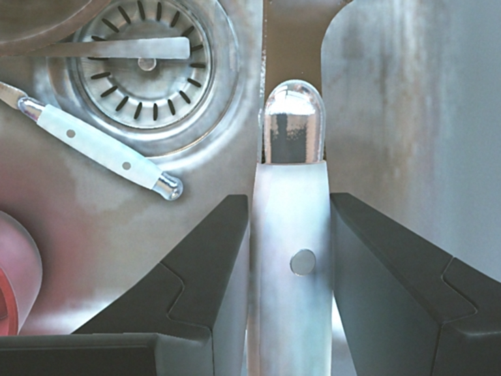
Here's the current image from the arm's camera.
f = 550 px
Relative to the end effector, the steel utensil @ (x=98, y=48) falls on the left.
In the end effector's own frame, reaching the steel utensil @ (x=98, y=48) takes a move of 9.0 cm left, 1.7 cm down and 22.8 cm forward.
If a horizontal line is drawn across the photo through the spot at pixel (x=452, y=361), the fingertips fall above it.
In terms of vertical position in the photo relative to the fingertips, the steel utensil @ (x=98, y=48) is further up.
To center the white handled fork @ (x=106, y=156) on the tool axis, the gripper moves 8.4 cm left and 7.1 cm down.
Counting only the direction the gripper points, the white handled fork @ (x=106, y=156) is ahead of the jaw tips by 19.2 cm.
